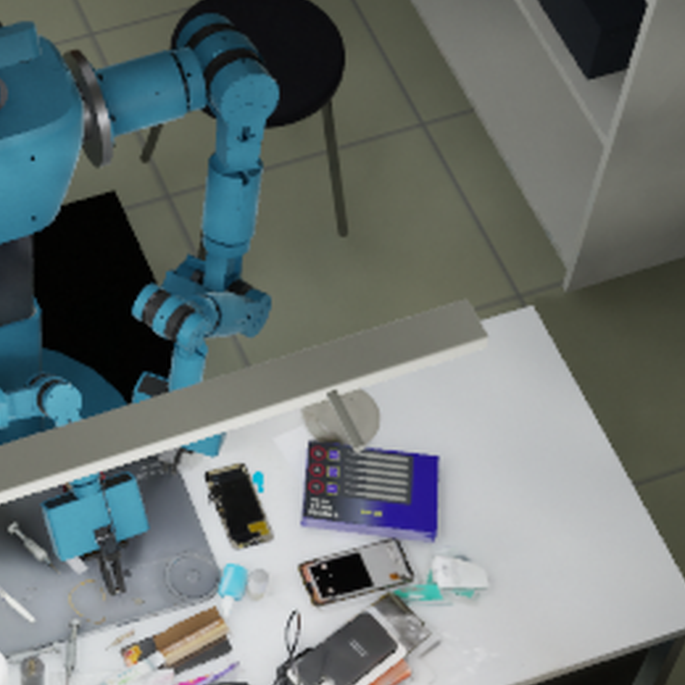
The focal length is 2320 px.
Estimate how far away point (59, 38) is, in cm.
509.5
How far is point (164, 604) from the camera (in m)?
3.48
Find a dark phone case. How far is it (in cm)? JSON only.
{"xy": [354, 665], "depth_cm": 338.4}
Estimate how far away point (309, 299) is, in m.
4.71
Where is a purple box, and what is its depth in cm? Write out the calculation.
Position in the image: (330, 501)
Edges: (303, 483), (436, 499)
Span in pixels = √((436 − 303)² + (499 − 483)²) = 134 px
True span ≈ 20.6 cm
Distance = focal length × true span / span in pixels = 2320 × 20.6 / 134 = 356.7 cm
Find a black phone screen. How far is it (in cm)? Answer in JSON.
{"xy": [243, 496], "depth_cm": 358.6}
